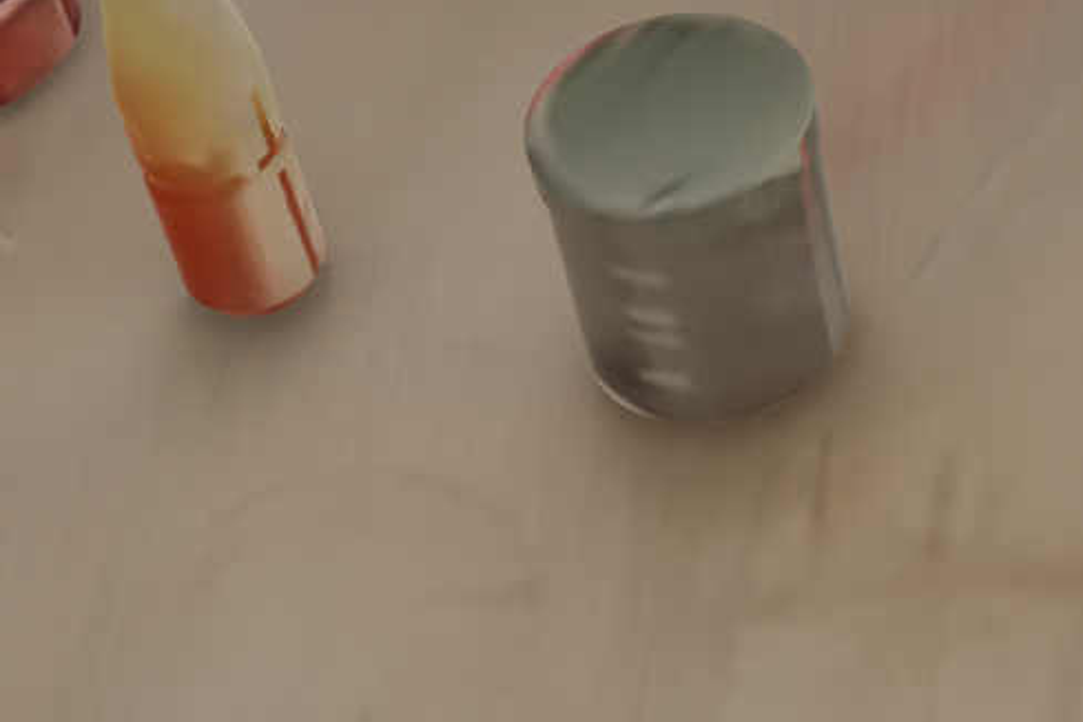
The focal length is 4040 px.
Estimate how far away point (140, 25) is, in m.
1.414
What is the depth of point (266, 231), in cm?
148.2
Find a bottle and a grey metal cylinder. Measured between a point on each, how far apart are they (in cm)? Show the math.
Bottle: pixel (200, 114), depth ≈ 143.6 cm
Grey metal cylinder: pixel (632, 171), depth ≈ 137.2 cm
Gap across the image ≈ 15.7 cm
Depth gap = 143.6 - 137.2 = 6.4 cm
Distance = √(gap across the image² + depth gap²) = √(15.7² + 6.4²) = 17.0 cm
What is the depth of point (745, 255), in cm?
137.6
